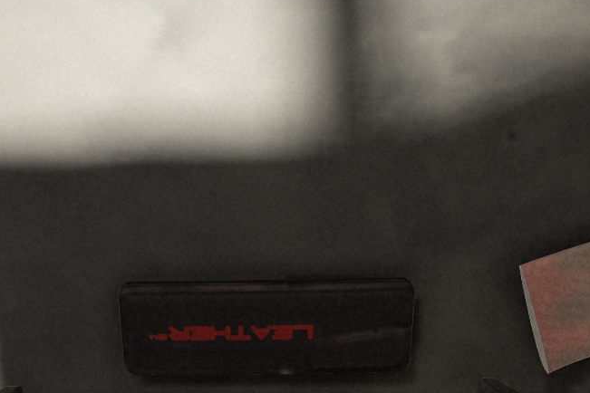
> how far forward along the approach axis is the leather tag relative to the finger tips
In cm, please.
Roughly 2.3 cm.
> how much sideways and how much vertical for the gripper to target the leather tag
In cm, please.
0.4 cm to the left, 0.3 cm up.
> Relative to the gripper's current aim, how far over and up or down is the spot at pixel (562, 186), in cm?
6.8 cm to the right, 3.3 cm up.
